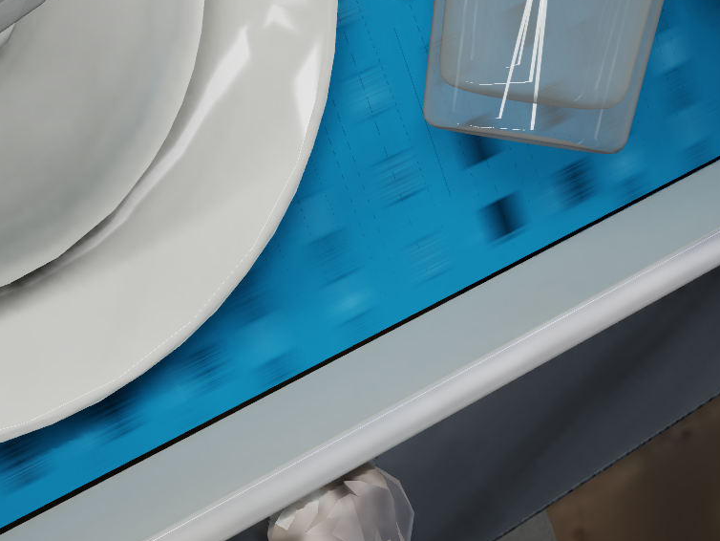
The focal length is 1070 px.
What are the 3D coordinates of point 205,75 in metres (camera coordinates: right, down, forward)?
(-0.029, -0.036, 0.198)

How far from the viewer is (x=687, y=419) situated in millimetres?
1371

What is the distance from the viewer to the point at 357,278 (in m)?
0.228

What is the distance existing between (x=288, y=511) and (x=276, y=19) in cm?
9.4

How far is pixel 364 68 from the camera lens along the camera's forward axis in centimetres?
22.3

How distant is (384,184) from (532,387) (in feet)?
0.183

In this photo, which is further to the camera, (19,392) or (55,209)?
(19,392)

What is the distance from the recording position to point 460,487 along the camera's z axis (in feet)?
0.763

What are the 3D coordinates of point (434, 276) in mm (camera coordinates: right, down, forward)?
(16, 1, 235)

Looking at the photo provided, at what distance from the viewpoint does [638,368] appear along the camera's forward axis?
25.0cm

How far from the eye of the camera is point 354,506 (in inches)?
8.09

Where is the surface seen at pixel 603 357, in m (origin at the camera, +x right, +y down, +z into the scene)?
(0.055, 0.020, 0.245)

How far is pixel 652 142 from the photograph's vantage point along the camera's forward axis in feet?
0.832

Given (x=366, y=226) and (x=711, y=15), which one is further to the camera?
(x=711, y=15)

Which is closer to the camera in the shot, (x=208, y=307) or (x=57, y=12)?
(x=57, y=12)

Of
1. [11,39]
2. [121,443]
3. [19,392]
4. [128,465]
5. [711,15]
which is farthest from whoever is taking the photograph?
[711,15]

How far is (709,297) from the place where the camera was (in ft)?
0.841

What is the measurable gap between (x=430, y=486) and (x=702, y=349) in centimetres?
7.7

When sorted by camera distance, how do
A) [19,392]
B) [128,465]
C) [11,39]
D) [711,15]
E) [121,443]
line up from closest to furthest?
[11,39] → [19,392] → [121,443] → [128,465] → [711,15]

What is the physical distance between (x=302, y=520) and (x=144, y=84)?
9.3cm

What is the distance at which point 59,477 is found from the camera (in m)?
0.207

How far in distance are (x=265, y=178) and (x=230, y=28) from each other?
0.029 m
